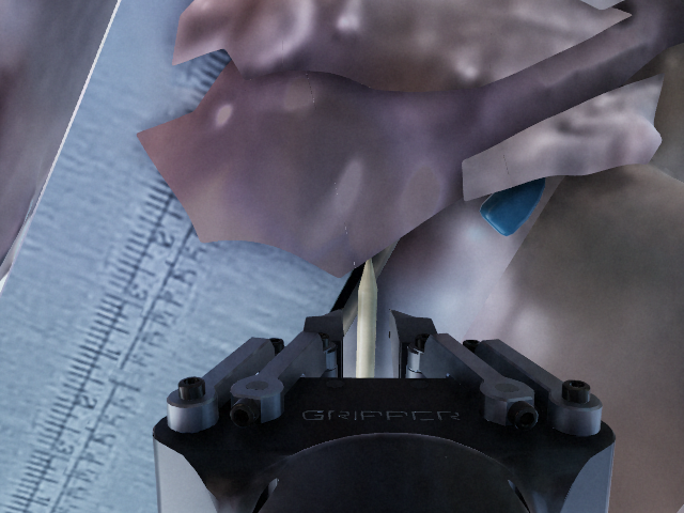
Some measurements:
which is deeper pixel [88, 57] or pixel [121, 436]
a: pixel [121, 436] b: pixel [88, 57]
b
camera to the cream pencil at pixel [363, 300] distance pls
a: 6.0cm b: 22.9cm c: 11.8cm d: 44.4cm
b
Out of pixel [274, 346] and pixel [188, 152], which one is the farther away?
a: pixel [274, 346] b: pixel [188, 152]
b
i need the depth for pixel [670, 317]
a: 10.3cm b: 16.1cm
b
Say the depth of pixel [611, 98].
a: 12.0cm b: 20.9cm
b
